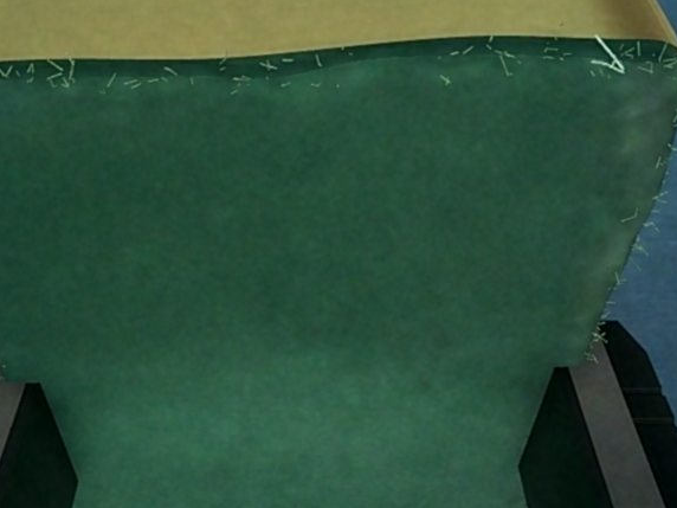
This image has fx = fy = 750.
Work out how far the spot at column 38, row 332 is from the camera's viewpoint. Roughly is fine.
0.08 metres.
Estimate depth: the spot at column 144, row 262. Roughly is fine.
0.07 metres.
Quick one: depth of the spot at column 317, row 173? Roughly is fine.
0.06 metres.
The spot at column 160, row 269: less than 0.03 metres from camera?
No.
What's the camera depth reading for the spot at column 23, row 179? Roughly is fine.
0.06 metres.
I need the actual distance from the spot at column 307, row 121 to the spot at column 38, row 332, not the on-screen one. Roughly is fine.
0.04 metres.
